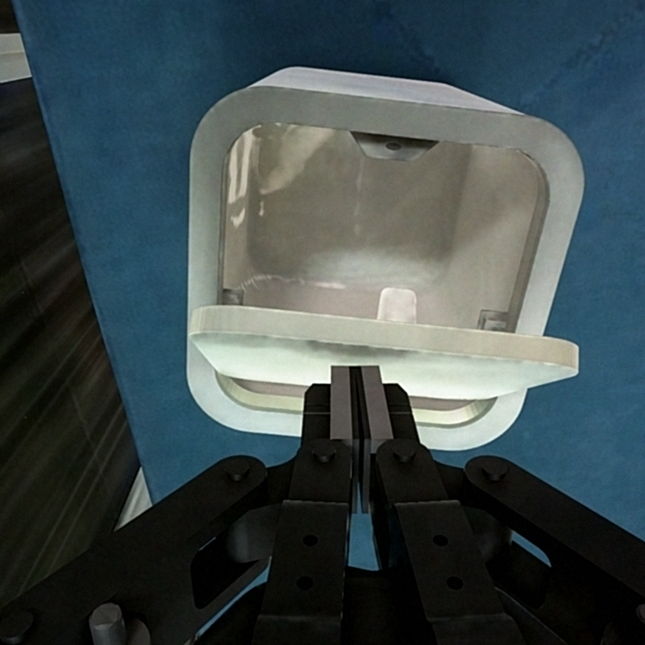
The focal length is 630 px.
### From the camera, how far is pixel column 385, row 266? Measure in m.
Approx. 0.409 m.

### From the camera, how far is the white bin @ column 489, row 196? Measure in m.
Approx. 0.324 m.

### From the camera, how far is pixel column 420, row 452? Measure in m.
Approx. 0.137 m.

### From the camera, how far is pixel column 156, row 507? Measure in m.
Approx. 0.121 m.

### From the camera, how far is pixel column 43, row 80? Measure in m.
Approx. 0.364 m.

### From the camera, how far is pixel column 134, row 240? Measure in m.
Approx. 0.405 m.

